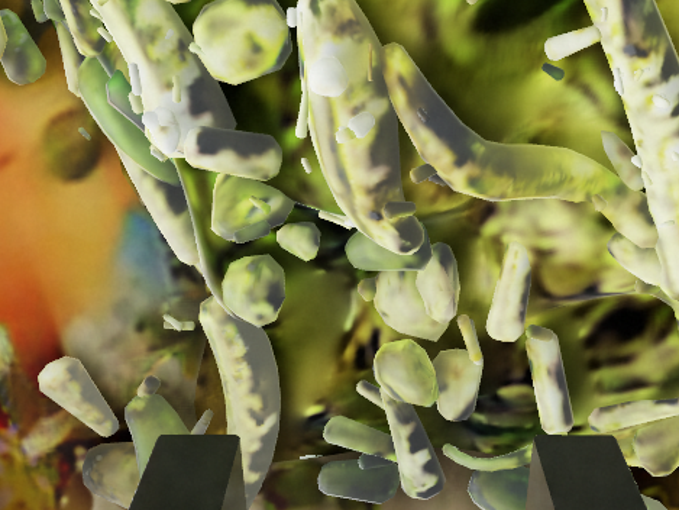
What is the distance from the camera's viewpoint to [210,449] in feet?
0.250

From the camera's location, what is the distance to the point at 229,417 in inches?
9.85

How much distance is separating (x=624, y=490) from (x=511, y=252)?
0.140 meters

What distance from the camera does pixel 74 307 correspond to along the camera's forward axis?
25.4 cm

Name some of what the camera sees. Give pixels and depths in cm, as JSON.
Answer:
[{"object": "pepper slice", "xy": [107, 481], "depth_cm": 25.7}, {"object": "tapered vegetable chunk", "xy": [76, 387], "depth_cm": 25.1}]

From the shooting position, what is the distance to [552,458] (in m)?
0.074

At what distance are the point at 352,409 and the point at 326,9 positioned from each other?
0.115 metres

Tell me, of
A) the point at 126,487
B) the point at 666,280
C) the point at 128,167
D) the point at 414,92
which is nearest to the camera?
the point at 414,92

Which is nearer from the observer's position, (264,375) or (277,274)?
(277,274)

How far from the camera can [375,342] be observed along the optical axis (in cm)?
23.6

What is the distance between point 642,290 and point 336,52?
9.3cm

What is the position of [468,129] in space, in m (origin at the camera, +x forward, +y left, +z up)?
(0.182, -0.027, 0.026)

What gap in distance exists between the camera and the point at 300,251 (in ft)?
0.693

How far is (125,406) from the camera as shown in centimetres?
26.0

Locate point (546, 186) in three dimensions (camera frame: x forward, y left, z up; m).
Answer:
(0.192, -0.046, 0.015)

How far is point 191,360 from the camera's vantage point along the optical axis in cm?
25.5

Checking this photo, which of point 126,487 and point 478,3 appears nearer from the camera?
point 478,3

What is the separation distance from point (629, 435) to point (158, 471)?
0.197m
